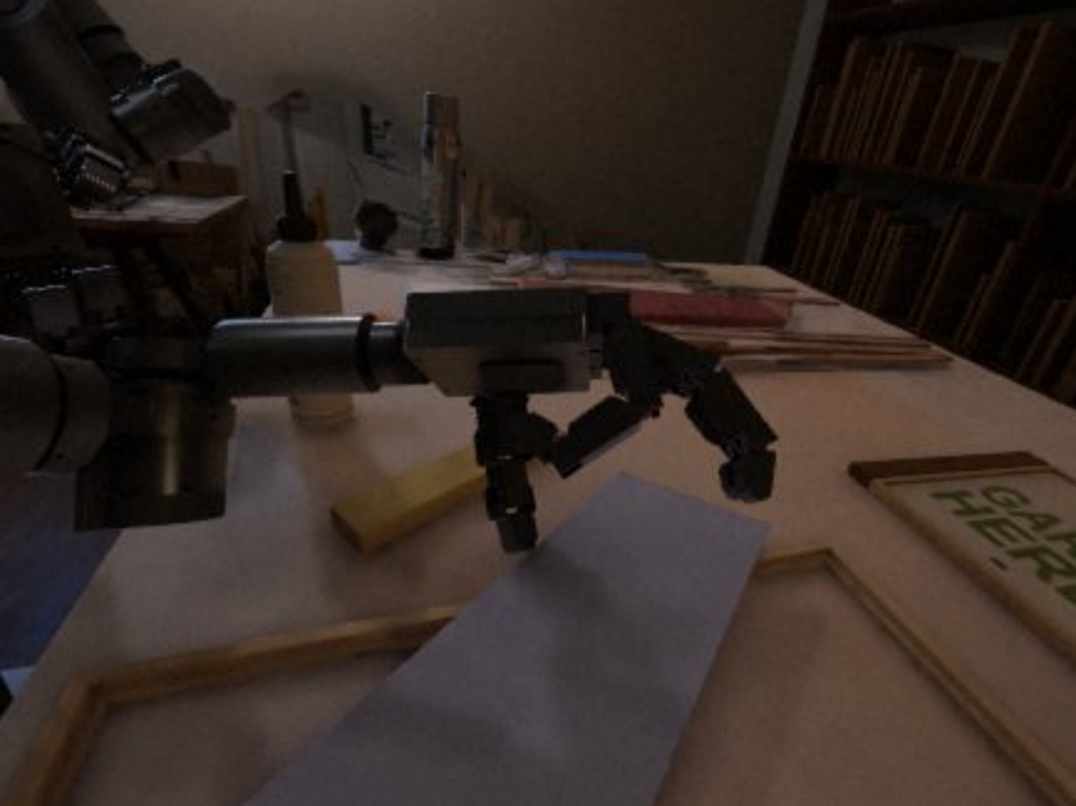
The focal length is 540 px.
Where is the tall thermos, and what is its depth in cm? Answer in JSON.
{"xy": [437, 159], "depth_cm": 107.5}
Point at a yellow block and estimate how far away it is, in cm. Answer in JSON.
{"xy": [454, 474], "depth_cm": 47.6}
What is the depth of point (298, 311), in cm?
49.3
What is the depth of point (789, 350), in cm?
87.6
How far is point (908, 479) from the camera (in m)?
0.57
